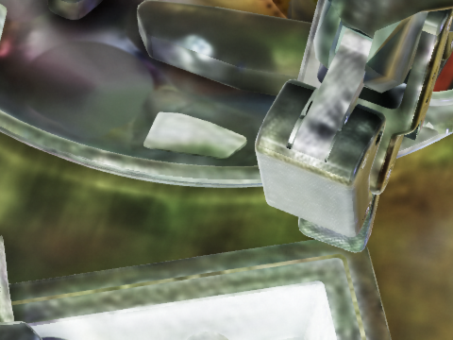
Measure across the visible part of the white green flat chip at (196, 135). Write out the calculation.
Real size ≈ 3.6 cm
Endpoints: (151, 128), (245, 144)
Apparent size = √((245 − 151)² + (144 − 128)²) = 95 px
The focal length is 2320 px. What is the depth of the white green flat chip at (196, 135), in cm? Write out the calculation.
Depth = focal length × real size ÷ apparent size = 2320 × 3.6 ÷ 95 = 87.9 cm
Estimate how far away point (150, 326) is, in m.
0.792
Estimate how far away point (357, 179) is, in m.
0.593
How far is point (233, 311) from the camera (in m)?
0.793
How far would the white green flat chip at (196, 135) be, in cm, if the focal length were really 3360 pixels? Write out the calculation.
Depth = focal length × real size ÷ apparent size = 3360 × 3.6 ÷ 95 = 127.3 cm
